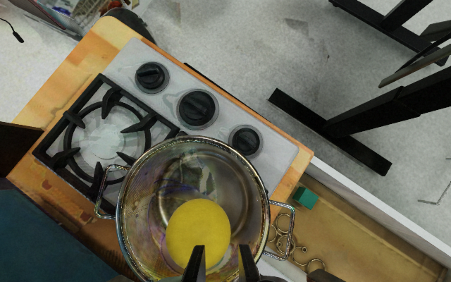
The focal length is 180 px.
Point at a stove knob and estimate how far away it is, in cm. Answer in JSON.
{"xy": [154, 80], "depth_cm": 23.9}
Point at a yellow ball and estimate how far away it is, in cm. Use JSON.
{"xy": [194, 231], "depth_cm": 14.5}
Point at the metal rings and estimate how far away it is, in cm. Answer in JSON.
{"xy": [281, 235], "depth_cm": 32.0}
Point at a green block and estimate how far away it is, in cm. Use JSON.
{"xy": [302, 196], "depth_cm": 30.6}
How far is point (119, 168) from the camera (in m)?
0.162
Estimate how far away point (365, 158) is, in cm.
77.8
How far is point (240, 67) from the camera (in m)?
0.883
